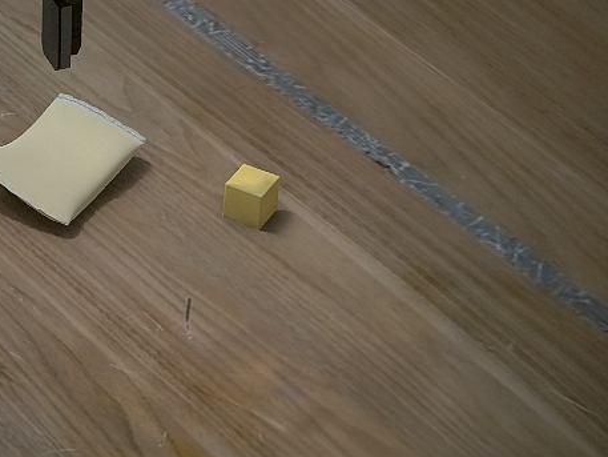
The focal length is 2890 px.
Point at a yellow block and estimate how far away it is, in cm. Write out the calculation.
Location: (246, 188)
Opposite edges: (241, 223), (260, 169)
Apparent span = sqrt((260 - 241)**2 + (223 - 169)**2) = 57 px
Real span ~ 3.5 cm
Distance from the camera = focal length * real span / apparent span = 2890 * 3.5 / 57 = 177.5 cm
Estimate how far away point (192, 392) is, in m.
1.606
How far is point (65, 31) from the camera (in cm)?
136.0
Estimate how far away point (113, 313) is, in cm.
165.7
